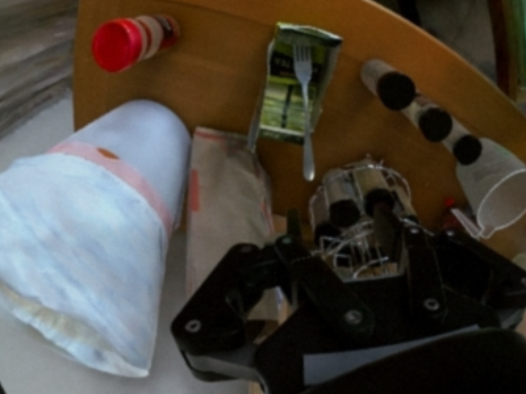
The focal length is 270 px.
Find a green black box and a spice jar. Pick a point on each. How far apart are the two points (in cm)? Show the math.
Green black box: pixel (274, 105), depth ≈ 32.8 cm
Spice jar: pixel (342, 210), depth ≈ 35.5 cm
Offset across the image ≈ 16.1 cm
Depth offset = 35.5 − 32.8 = 2.7 cm
Distance = √(offset across the image² + depth offset²) = √(16.1² + 2.7²) = 16.3 cm
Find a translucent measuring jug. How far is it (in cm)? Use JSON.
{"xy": [495, 171], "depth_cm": 31.8}
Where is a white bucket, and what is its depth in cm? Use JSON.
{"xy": [83, 256], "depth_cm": 15.0}
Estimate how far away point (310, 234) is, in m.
0.496
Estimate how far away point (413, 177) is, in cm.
44.7
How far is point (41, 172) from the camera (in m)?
0.163
